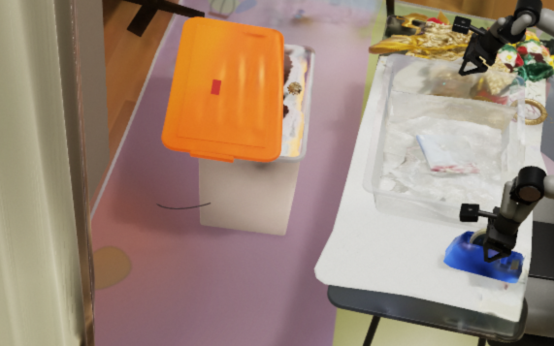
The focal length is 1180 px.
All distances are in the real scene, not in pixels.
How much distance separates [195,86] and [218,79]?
0.232 feet

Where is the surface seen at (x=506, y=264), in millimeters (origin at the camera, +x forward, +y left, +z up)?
(2809, -544, -216)

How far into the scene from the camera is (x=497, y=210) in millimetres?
2772

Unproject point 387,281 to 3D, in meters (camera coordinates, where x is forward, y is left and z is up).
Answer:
(2.806, -0.262, -0.257)

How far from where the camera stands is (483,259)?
9.185 ft

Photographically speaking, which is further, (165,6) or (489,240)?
(165,6)

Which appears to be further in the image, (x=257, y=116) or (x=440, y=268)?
(x=257, y=116)

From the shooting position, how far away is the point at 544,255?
10.415 ft

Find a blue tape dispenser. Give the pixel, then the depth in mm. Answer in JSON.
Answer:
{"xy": [466, 257], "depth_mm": 2810}

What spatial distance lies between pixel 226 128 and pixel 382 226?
0.535 m

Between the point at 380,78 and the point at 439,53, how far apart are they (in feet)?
0.585

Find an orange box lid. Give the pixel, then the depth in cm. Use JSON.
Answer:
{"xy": [244, 122], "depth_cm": 320.0}

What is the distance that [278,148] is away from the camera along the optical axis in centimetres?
313.9

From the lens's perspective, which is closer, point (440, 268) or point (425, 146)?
point (440, 268)

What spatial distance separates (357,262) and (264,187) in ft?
1.672

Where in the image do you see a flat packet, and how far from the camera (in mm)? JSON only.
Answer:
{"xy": [442, 160], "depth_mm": 3039}

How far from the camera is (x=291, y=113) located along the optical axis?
329.8 cm

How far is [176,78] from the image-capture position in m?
3.314

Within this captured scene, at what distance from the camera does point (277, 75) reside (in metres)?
3.340

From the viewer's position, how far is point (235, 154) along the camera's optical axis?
3.118 m
